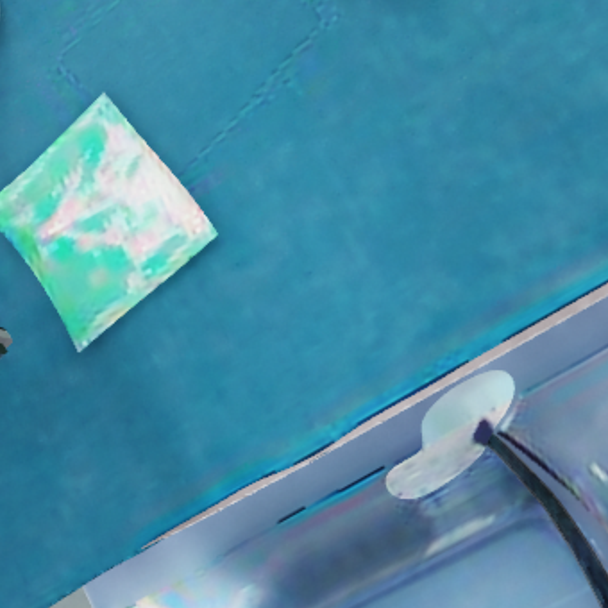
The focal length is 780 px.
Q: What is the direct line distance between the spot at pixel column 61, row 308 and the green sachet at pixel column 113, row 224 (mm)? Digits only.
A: 50
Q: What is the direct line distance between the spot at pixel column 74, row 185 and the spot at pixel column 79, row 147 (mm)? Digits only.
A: 20
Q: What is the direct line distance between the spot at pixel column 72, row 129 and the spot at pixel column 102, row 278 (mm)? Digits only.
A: 81
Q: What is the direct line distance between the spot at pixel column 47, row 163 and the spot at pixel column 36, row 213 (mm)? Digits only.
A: 27
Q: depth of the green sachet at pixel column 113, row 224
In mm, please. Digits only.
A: 381
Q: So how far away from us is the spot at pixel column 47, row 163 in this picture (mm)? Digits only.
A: 396
